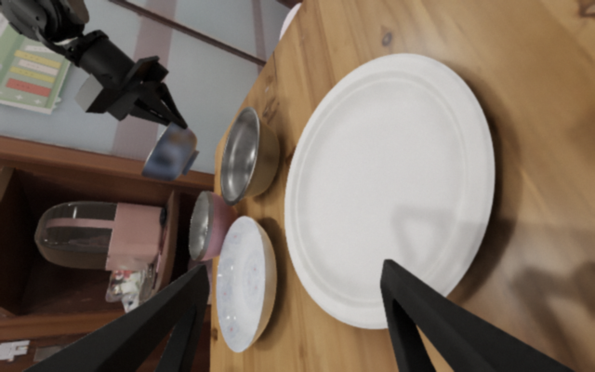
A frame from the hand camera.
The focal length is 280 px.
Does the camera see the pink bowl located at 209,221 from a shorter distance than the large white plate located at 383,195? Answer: no
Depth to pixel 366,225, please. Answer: around 25.3 cm
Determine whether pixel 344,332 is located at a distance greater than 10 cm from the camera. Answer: yes
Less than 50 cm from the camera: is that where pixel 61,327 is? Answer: no
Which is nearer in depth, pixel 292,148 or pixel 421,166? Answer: pixel 421,166
